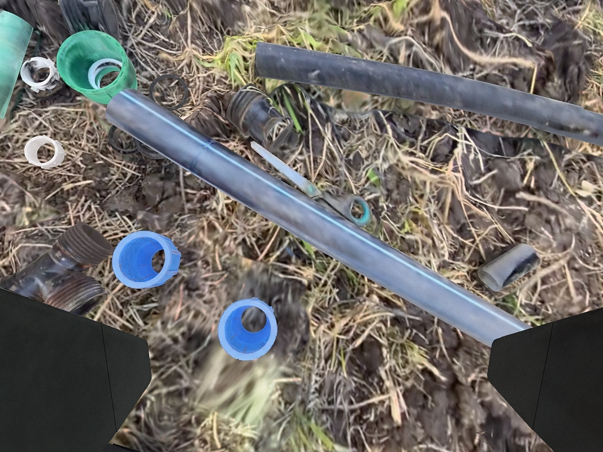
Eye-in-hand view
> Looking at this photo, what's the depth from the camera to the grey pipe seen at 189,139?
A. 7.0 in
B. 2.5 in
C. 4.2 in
A
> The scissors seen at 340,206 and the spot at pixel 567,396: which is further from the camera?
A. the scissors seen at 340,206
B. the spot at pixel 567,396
A
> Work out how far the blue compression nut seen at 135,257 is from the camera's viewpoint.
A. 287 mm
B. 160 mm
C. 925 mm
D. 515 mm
A
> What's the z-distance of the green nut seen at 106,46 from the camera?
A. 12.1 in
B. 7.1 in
A
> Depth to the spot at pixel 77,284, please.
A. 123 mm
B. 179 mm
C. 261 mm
C
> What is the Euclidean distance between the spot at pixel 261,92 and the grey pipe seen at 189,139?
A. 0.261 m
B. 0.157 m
B
